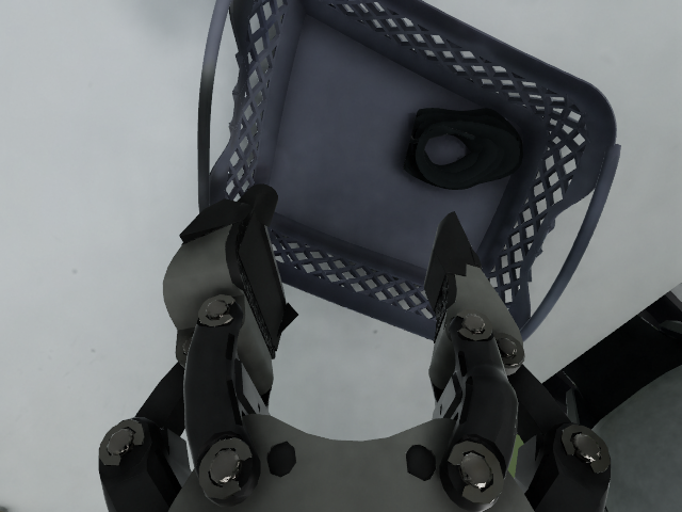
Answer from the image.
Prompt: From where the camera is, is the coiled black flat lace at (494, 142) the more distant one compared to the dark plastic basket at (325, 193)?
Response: No

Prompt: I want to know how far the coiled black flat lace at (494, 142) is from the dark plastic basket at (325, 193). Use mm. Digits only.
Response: 114

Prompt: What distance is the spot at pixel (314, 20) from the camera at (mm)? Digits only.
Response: 200

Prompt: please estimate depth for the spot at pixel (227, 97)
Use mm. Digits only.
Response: 222

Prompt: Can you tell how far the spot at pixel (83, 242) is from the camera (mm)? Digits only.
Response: 269

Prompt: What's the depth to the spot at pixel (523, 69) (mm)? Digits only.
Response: 153

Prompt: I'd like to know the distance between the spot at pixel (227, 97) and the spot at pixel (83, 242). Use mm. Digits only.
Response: 171

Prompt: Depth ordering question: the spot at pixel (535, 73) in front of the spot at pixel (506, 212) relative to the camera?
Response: Yes

